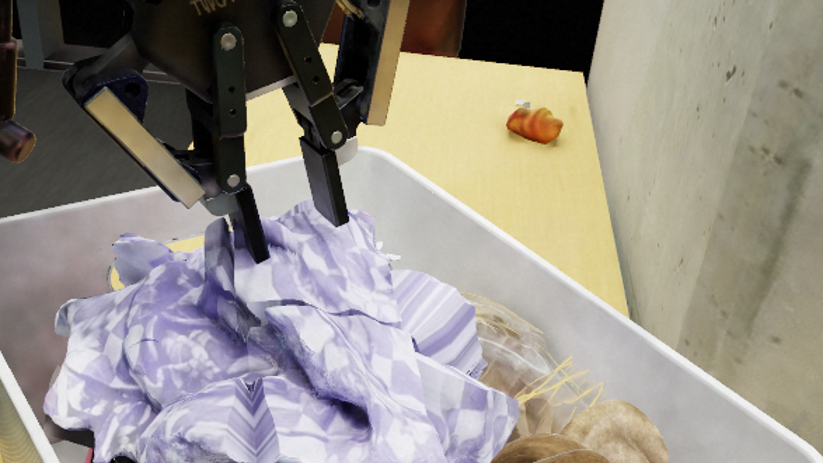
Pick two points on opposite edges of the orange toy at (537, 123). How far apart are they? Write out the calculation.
Real size ≈ 5.9 cm
Edges: (514, 112), (559, 134)
Size in the image = √((559 − 514)² + (134 − 112)²) = 50 px
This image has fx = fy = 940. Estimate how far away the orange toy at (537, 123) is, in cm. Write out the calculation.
Distance = focal length × real size ÷ size in the image = 940 × 5.9 ÷ 50 = 110.9 cm
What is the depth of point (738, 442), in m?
0.446
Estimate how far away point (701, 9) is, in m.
0.680
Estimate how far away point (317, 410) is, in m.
0.378
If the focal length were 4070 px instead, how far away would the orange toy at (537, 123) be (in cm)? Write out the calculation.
Distance = focal length × real size ÷ size in the image = 4070 × 5.9 ÷ 50 = 480.3 cm
